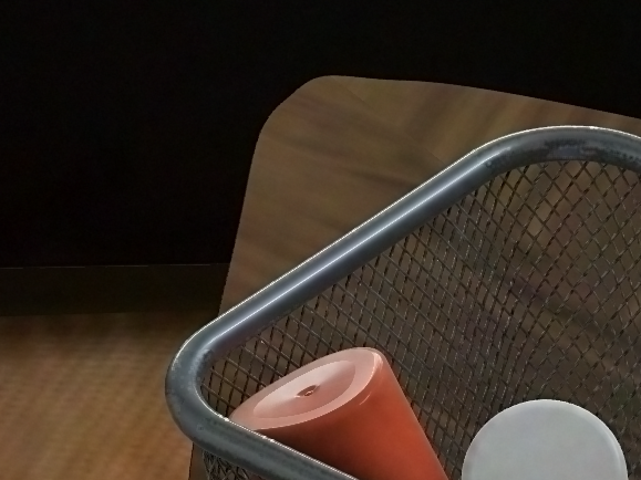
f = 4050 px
camera depth of the surface at column 597, row 147 (cm)	63
point-to-point distance the surface at column 176, row 218–the surface at column 126, row 259 (cm)	4
the surface at column 481, row 132 camera depth (cm)	84
the surface at column 16, row 461 or the surface at column 254, row 367 nearer camera	surface at column 254, row 367
the surface at column 176, row 218 distance from lens (cm)	236
the surface at column 126, row 259 distance from lens (cm)	237
